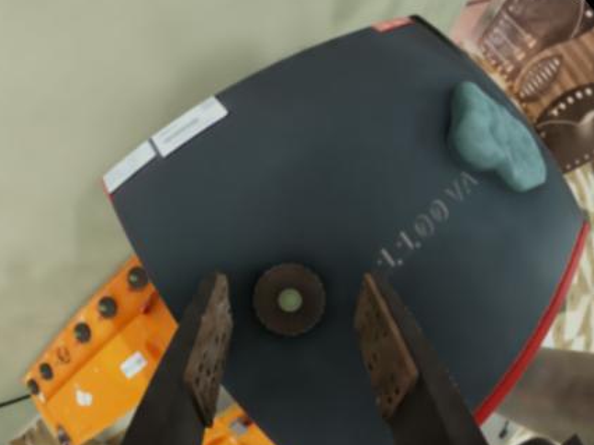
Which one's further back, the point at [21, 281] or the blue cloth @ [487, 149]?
point at [21, 281]

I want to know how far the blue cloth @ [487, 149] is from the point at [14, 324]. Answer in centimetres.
54.8

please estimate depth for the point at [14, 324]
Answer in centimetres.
19.8

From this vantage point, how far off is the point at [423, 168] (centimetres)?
15.6

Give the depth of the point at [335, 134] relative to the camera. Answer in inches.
6.2

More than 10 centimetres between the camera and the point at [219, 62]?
Yep.

